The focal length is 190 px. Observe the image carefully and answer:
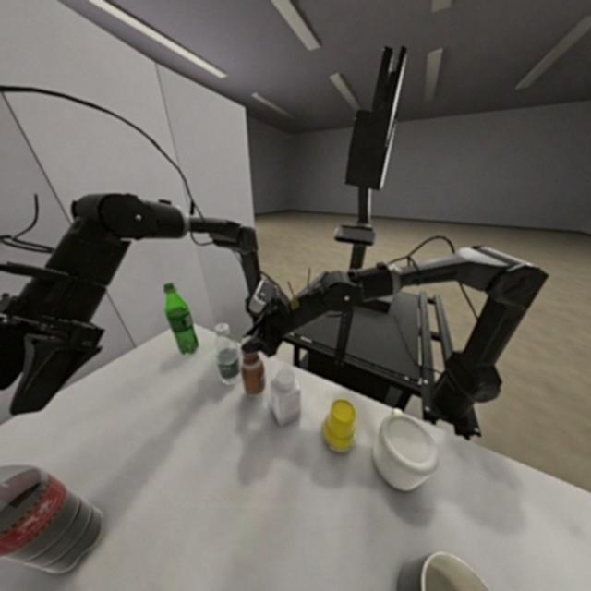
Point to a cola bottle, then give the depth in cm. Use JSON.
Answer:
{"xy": [47, 533], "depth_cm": 23.0}

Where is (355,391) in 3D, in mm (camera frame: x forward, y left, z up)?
(954, -296, -475)

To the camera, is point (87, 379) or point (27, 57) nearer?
point (27, 57)

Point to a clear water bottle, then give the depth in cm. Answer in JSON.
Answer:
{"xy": [228, 355], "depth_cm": 47.6}

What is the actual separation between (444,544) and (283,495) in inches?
10.12

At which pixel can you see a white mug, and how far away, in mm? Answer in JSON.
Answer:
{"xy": [400, 465], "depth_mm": 311}

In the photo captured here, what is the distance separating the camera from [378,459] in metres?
0.363

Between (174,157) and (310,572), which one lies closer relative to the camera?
(310,572)

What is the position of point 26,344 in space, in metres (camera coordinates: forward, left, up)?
(0.181, 0.254, -0.047)

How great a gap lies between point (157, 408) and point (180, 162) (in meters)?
0.805

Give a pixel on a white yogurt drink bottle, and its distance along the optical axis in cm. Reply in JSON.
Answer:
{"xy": [286, 412], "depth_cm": 42.4}

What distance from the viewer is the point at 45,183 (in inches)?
16.23

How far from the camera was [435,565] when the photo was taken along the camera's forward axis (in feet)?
0.869

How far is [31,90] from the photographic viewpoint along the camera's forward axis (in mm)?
193

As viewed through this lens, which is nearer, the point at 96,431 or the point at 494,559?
the point at 494,559

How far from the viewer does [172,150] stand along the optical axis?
2.204 feet

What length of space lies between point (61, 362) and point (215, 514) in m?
0.334

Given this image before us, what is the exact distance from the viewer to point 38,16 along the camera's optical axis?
14.63 inches

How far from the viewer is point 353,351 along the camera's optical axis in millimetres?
734

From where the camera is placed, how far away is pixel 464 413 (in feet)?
1.559

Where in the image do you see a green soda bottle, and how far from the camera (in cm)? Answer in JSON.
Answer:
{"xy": [185, 324], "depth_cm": 56.1}

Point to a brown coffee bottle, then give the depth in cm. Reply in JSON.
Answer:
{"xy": [251, 383], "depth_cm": 44.8}

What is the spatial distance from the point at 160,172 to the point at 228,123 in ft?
1.381
